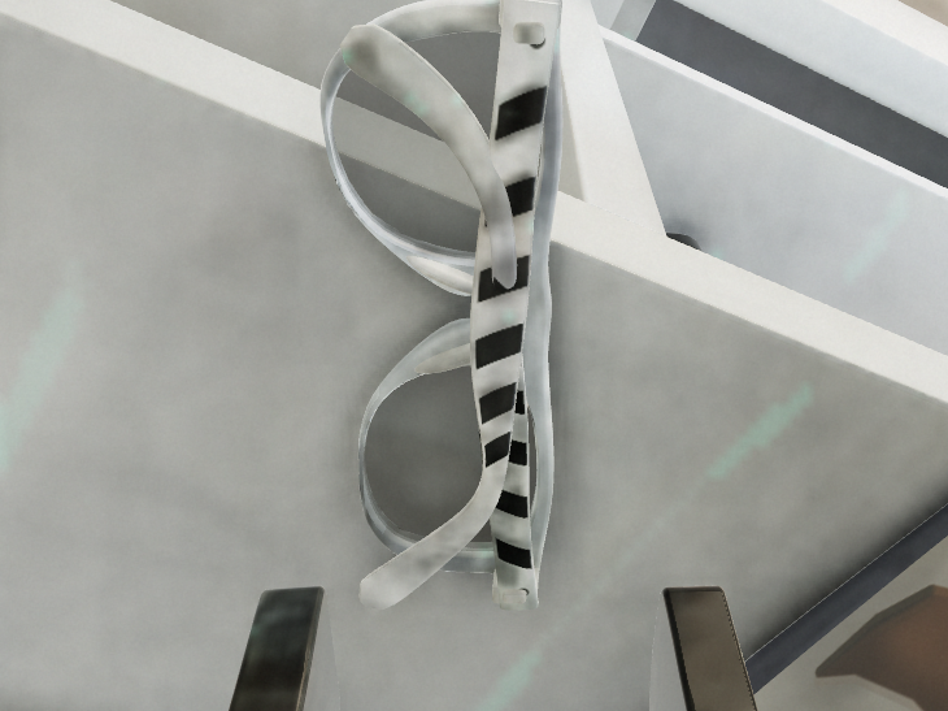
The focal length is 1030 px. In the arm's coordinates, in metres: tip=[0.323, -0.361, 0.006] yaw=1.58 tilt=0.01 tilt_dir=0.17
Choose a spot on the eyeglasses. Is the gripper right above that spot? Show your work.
Eyeglasses: pixel (475, 170)
Going straight down, the gripper lands at: (495, 370)
Error right in the image ≈ -0.004 m
Error up in the image ≈ 0.033 m
Image right, in the arm's axes = (cos(yaw), sin(yaw)) = (cos(1.58), sin(1.58)) = (-0.009, 1.000)
Image up, in the arm's axes = (-sin(yaw), cos(yaw)) = (-1.000, -0.009)
Move = error right × image right + error up × image up = -0.004 × (-0.009, 1.000) + 0.033 × (-1.000, -0.009) = (-0.033, -0.004) m
Goal = tip + move = (0.323, -0.361) + (-0.033, -0.004) = (0.290, -0.365) m
Length of the move = √((-0.033)² + (-0.004)²) = 0.033 m
Lined up (within 0.02 m)? 0.033 ≥ 0.02, so no
